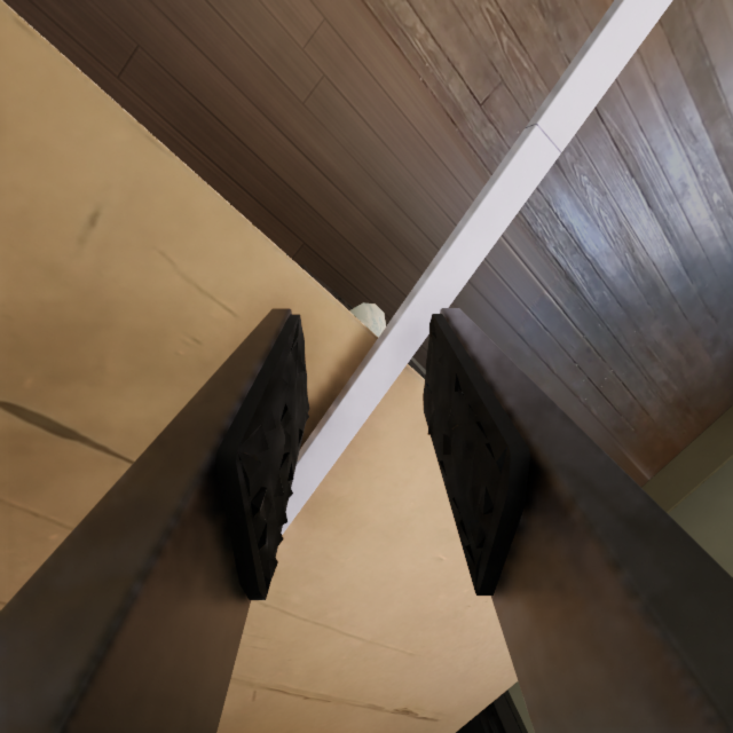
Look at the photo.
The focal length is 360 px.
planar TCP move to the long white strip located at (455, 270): 25 millimeters to the right, 15 millimeters up.
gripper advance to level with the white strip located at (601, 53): 38 millimeters.
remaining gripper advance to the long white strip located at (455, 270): 27 millimeters.
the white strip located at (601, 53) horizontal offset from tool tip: 57 millimeters to the right.
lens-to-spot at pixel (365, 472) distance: 122 millimeters.
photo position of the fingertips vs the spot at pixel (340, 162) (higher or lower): Lower.
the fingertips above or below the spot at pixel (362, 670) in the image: Above.
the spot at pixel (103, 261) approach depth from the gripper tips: 16 millimeters.
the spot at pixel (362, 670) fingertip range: 166 millimeters.
